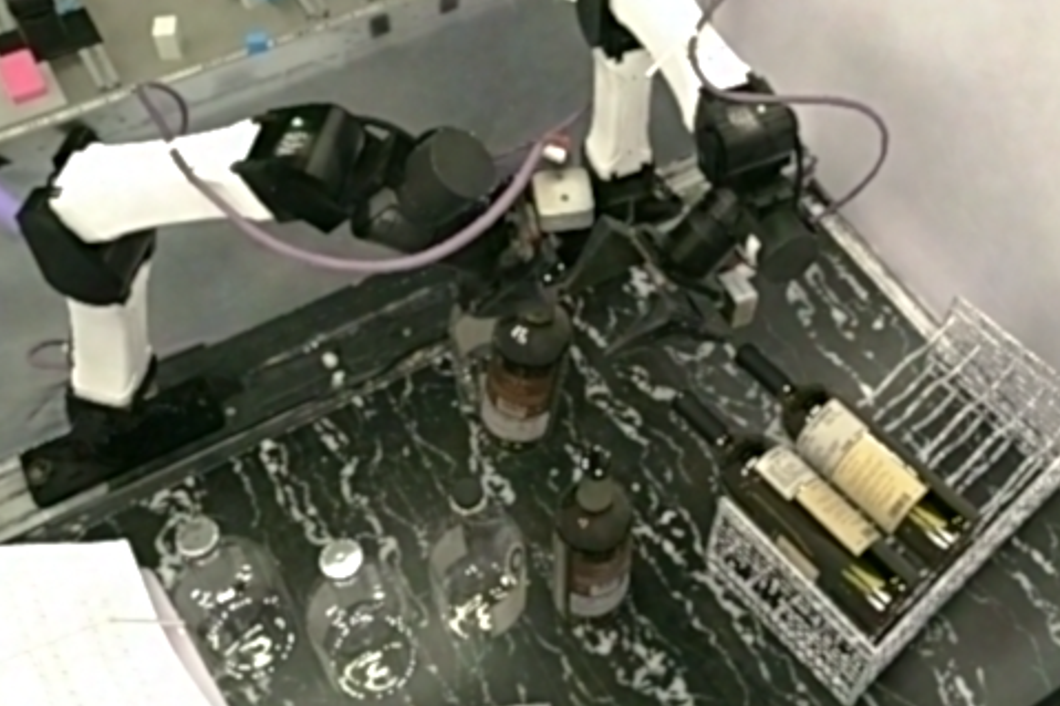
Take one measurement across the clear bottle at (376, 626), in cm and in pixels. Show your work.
Real size ~ 8.9 cm
Edge pixels: (316, 652), (413, 611)
Size in the image = sqrt((413 - 316)**2 + (652 - 611)**2) = 105 px
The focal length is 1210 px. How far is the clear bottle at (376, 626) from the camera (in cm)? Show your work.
Depth = focal length * real size / size in the image = 1210 * 8.9 / 105 = 102.6 cm
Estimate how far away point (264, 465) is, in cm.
130.5
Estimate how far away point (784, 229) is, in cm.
104.6
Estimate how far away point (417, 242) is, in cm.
92.3
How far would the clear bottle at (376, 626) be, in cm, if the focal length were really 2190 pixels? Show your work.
Depth = focal length * real size / size in the image = 2190 * 8.9 / 105 = 185.6 cm
